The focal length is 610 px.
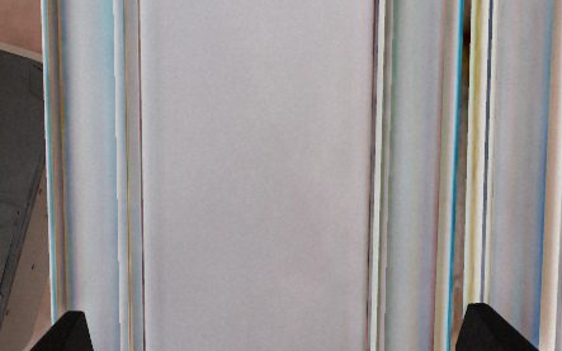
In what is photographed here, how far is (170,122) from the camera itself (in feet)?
0.342

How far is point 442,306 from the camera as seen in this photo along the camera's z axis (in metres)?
0.135

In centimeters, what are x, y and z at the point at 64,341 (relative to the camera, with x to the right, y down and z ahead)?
(-3.5, 2.7, 9.7)

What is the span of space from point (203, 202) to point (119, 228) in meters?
0.029

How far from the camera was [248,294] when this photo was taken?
110 millimetres

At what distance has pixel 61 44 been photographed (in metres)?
0.125

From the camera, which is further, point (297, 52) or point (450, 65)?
point (450, 65)

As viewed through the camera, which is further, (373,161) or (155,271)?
(373,161)

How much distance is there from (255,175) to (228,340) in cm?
3.0

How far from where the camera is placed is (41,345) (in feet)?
0.314

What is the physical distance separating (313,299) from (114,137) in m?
0.055

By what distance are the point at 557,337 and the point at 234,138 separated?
0.225 ft

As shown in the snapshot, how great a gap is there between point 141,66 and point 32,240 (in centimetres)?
79.1

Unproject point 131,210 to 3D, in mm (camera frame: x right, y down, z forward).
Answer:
(-32, 8, 131)

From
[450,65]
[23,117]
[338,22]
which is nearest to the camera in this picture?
[338,22]

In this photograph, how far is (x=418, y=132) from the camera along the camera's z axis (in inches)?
5.25

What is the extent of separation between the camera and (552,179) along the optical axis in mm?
113

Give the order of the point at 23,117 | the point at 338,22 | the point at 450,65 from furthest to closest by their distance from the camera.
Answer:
the point at 23,117, the point at 450,65, the point at 338,22

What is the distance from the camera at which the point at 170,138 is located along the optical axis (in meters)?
0.105

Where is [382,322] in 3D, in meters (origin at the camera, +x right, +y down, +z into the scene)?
(0.022, 0.032, 0.133)

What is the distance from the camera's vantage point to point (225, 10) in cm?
10.2

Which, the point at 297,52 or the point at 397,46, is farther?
the point at 397,46
